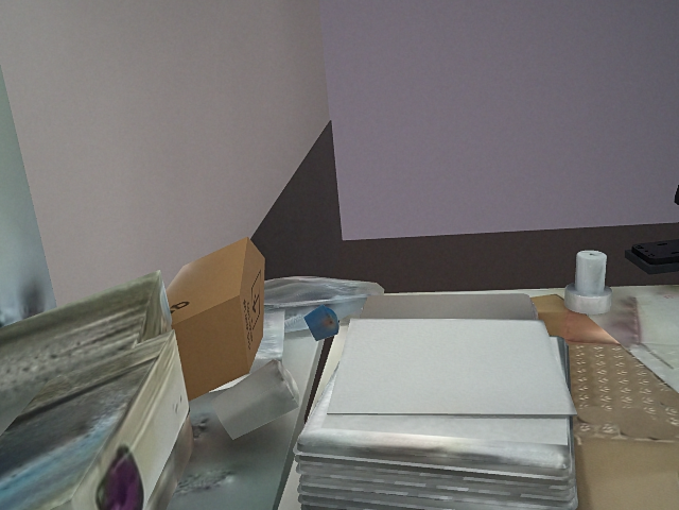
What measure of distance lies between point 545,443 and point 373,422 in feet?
0.430

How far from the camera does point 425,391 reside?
0.610 metres

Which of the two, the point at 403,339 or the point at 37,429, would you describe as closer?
the point at 37,429

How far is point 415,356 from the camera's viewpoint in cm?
67.1

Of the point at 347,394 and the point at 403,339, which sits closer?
the point at 347,394

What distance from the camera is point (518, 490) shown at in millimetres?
524

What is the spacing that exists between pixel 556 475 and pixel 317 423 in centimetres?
18.5

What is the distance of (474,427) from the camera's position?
560 millimetres

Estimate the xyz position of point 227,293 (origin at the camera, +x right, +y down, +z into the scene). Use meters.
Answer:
(-0.110, 0.038, 0.719)

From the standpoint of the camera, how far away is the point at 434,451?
1.760ft

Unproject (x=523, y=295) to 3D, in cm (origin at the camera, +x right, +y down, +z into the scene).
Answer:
(23.1, 5.1, 91.8)

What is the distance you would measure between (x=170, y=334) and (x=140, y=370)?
0.064m

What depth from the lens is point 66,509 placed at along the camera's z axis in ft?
1.377

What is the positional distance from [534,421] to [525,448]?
37 millimetres

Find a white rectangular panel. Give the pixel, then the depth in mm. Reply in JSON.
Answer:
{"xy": [389, 383], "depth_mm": 629}

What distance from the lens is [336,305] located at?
1016 mm

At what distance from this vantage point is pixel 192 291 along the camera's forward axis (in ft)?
2.413

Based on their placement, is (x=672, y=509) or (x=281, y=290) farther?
(x=281, y=290)

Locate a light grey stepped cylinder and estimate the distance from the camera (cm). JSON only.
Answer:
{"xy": [589, 286], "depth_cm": 98.2}
